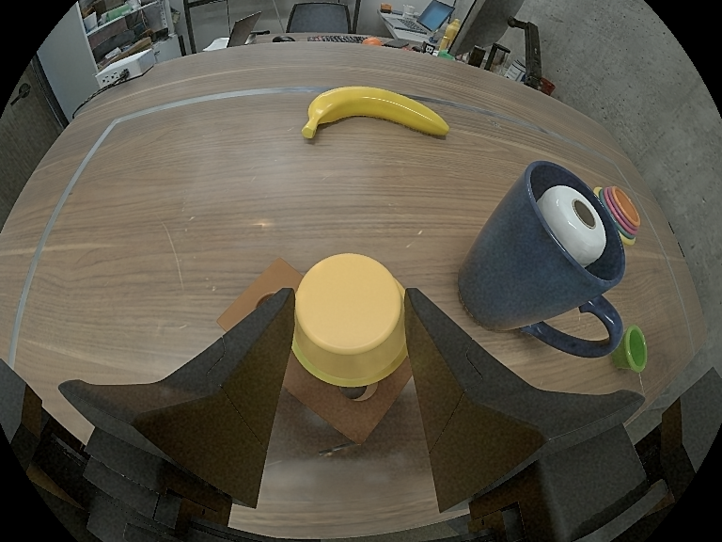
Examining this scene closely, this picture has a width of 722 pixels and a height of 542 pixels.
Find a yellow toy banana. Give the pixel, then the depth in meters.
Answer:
(350,102), 0.259 meters

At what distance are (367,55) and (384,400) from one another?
1.792 feet

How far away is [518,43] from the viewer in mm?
852

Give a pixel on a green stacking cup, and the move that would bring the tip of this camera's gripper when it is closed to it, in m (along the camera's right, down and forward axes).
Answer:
[629,356], offset (0.266, 0.072, 0.061)

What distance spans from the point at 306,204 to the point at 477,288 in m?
0.148

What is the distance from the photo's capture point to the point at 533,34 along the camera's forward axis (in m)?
0.515

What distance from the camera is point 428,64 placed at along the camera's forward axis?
0.420m

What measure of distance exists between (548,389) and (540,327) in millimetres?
64

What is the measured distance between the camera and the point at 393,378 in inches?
5.05

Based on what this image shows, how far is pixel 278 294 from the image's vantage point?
0.088m

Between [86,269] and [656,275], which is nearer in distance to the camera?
[86,269]

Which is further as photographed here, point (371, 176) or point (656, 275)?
point (656, 275)

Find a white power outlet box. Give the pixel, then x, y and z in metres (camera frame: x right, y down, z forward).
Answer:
(148, 60), at (-0.473, -0.467, 0.331)

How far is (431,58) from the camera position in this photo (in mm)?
444

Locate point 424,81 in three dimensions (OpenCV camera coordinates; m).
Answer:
(0.107, -0.320, 0.369)

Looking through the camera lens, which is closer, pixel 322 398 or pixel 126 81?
pixel 322 398

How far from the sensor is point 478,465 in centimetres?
3.9

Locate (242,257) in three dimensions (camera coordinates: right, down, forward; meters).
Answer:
(-0.089, -0.010, 0.189)

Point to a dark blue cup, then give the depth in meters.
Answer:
[512,293], 0.133 meters

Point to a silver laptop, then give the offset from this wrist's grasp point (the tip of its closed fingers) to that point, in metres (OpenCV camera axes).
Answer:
[430,14], offset (0.427, -1.573, 0.980)

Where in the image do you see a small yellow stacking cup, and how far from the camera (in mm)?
(339, 299), 84 mm

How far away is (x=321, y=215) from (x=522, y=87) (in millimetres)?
660

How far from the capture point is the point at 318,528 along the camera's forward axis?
0.113 meters
